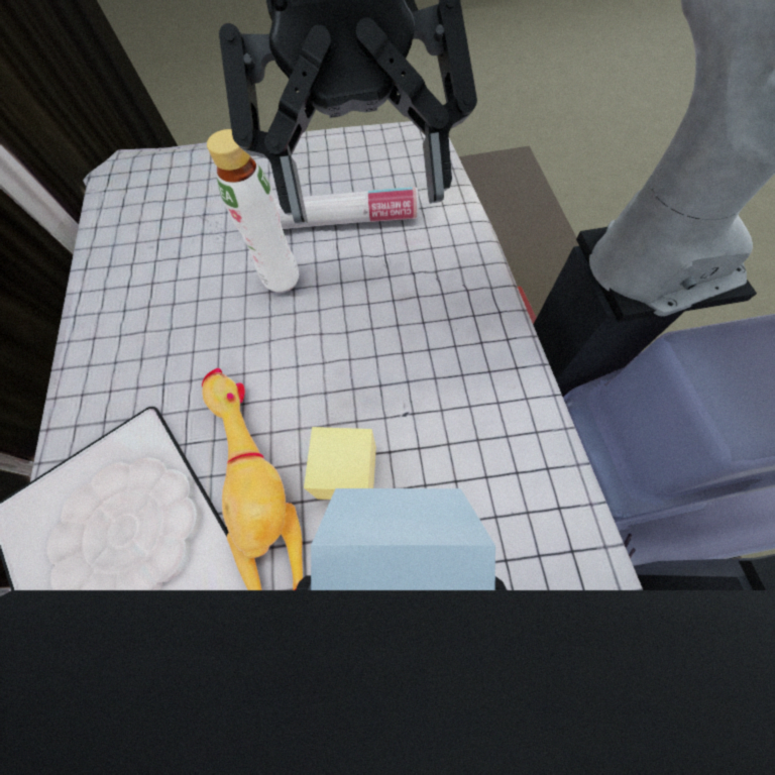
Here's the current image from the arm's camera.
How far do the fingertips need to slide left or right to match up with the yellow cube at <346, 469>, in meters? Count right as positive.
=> -0.051
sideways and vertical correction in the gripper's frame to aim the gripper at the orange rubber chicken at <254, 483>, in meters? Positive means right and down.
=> -0.156, 0.024
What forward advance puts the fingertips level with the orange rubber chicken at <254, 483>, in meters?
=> 0.255
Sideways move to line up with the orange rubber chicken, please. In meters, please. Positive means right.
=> -0.156
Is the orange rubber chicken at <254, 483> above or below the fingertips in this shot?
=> above
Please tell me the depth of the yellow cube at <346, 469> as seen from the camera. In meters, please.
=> 0.433
